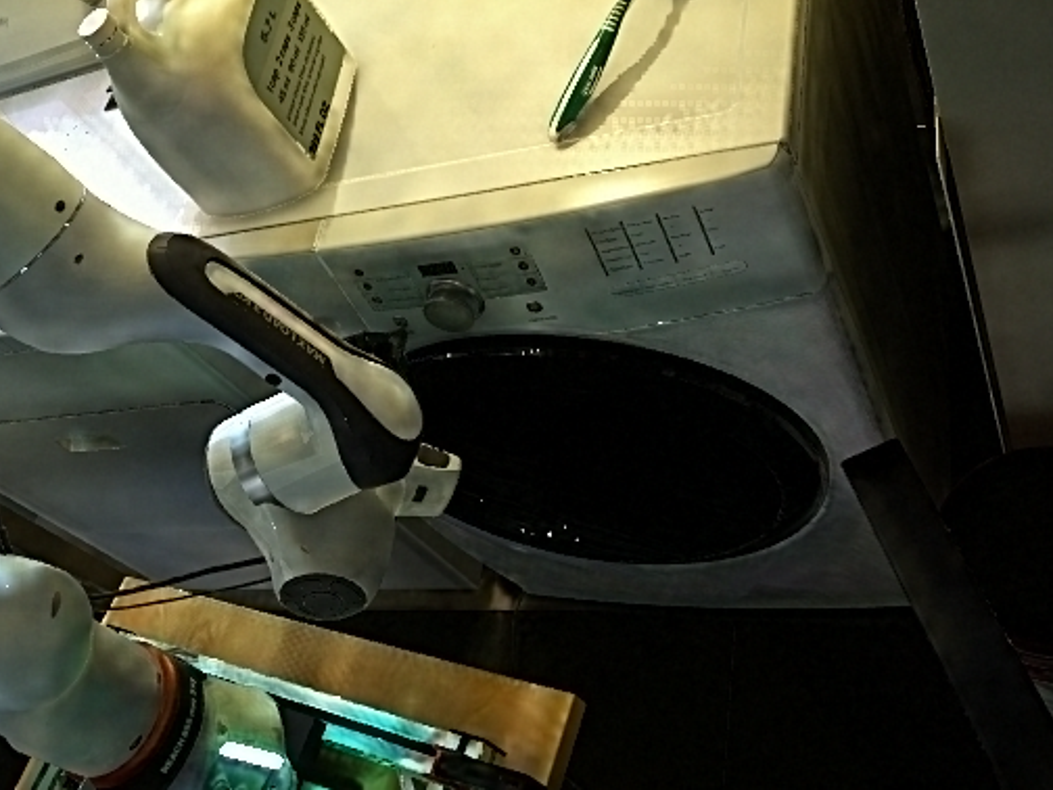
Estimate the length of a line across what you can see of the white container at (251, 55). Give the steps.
Actual size ≈ 23.9 cm
Opposite edges: (136, 138), (315, 4)
Size in the image = √((315 − 136)² + (138 − 4)²) = 224 px
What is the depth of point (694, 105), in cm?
98.3
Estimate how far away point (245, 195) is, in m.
1.158
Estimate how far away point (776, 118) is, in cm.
92.8
